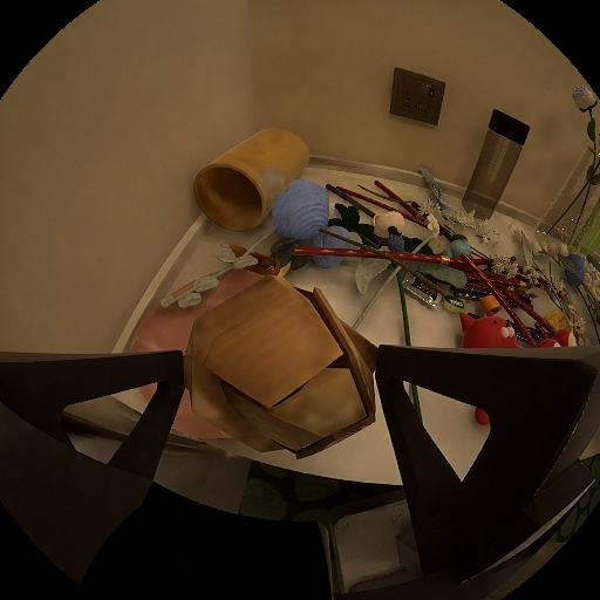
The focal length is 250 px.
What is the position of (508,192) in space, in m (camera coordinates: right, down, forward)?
(0.433, -0.223, 0.355)

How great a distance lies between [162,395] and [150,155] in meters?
0.227

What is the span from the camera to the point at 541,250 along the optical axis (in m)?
0.291

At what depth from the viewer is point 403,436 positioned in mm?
61

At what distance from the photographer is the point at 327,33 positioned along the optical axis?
0.741 ft

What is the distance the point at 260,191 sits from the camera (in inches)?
9.75

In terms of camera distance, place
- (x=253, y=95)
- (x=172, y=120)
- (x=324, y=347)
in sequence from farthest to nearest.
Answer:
(x=253, y=95) > (x=172, y=120) > (x=324, y=347)

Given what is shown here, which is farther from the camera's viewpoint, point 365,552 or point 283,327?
point 365,552

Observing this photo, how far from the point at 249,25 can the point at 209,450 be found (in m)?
0.788

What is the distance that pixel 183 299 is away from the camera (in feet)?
0.692

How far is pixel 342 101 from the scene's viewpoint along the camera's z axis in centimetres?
32.5

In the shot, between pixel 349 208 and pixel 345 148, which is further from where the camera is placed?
pixel 345 148

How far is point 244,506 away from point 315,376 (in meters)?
1.073

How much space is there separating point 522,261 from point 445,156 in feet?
0.767

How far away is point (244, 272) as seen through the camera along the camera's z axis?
0.781ft

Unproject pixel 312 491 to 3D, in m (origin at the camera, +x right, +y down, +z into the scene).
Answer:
(0.049, 0.761, 0.782)

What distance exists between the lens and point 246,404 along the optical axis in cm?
6.2
